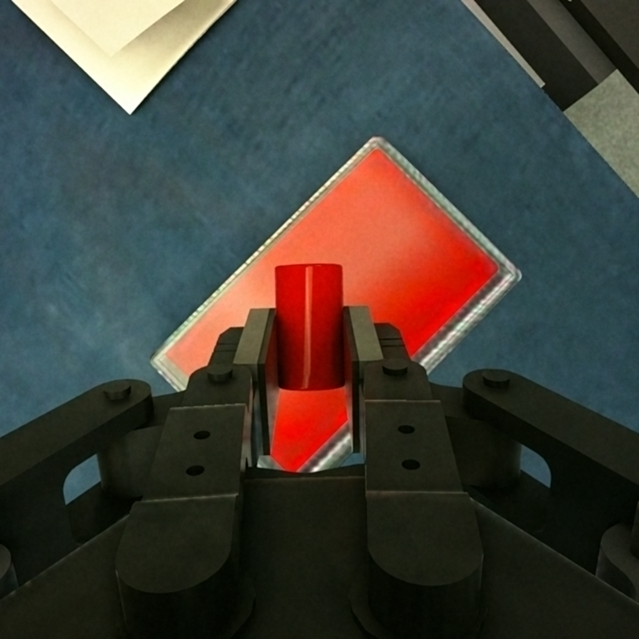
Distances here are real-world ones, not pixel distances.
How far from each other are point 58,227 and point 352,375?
17.6 cm

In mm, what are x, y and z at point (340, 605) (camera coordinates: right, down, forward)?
(2, 32, 70)

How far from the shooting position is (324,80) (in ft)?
0.844

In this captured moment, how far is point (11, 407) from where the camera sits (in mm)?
259

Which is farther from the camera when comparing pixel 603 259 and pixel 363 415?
pixel 603 259

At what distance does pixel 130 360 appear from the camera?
10.20 inches

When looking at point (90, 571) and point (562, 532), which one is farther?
point (562, 532)

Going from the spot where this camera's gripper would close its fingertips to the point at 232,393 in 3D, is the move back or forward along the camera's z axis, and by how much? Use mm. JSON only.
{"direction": "back", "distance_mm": 46}

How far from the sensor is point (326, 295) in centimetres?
15.5

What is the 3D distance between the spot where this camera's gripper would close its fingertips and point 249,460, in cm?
6.0

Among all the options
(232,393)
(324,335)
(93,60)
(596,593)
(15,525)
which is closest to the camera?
(596,593)

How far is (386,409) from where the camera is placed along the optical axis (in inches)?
3.90

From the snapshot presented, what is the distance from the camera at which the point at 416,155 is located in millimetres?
258

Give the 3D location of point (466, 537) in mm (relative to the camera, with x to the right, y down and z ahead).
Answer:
(16, 23, 68)

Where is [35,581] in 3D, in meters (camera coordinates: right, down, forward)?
(-0.034, 0.031, 0.076)

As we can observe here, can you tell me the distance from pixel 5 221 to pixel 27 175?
2.1 centimetres

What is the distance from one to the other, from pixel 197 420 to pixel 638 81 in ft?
0.795

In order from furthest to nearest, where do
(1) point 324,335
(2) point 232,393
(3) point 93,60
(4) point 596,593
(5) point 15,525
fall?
(3) point 93,60, (1) point 324,335, (2) point 232,393, (5) point 15,525, (4) point 596,593

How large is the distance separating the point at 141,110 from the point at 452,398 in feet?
0.633

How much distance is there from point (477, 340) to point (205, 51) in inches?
6.32

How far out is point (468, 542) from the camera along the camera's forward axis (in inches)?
2.63

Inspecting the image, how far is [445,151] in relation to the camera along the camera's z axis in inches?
10.18

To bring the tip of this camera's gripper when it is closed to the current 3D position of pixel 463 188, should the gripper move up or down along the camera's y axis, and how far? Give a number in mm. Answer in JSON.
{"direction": "up", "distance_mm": 62}

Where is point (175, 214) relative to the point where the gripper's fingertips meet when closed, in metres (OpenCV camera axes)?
(-0.056, -0.051, 0.096)

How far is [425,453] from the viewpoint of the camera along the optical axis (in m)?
0.087

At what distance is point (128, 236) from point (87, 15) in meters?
0.082
